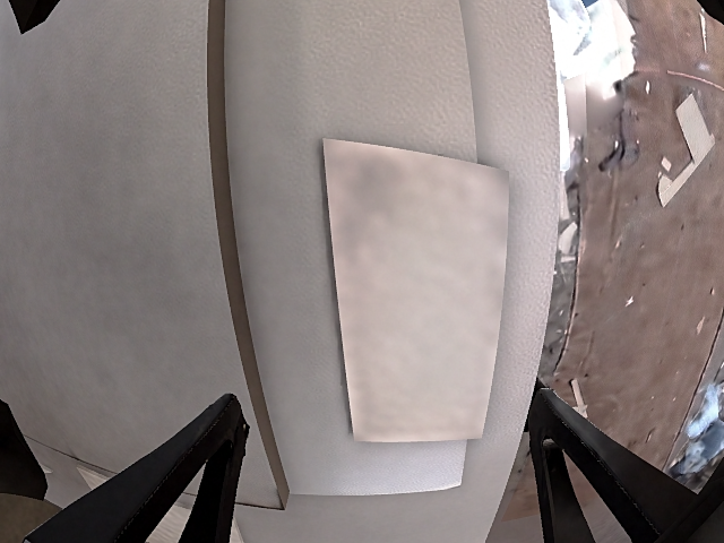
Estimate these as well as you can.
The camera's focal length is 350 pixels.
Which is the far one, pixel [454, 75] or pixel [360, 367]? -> pixel [360, 367]
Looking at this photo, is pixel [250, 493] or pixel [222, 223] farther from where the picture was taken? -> pixel [250, 493]
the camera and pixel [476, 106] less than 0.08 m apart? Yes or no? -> no
